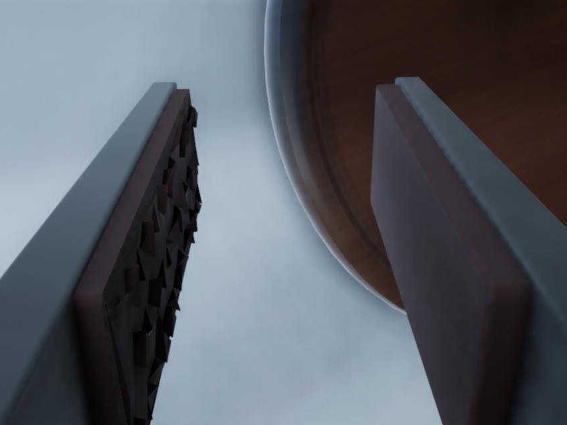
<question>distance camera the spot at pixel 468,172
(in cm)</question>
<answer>6.1 cm.</answer>
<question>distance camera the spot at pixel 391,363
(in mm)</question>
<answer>185 mm.</answer>
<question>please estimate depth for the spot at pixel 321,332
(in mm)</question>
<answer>174 mm.</answer>
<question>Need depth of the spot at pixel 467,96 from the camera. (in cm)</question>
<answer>16.0 cm.</answer>
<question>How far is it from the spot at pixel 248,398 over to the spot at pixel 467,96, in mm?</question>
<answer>97 mm.</answer>
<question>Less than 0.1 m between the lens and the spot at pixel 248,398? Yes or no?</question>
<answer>No.</answer>
